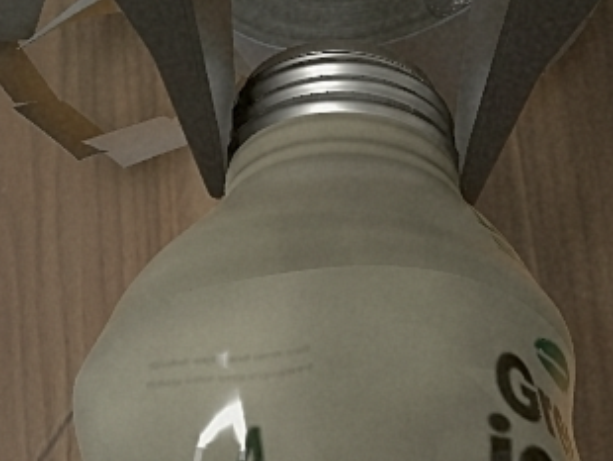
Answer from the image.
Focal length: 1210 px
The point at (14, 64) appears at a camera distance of 41 cm.
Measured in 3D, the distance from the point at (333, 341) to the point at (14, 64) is 29 cm.
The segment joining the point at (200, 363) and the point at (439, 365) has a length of 3 cm.
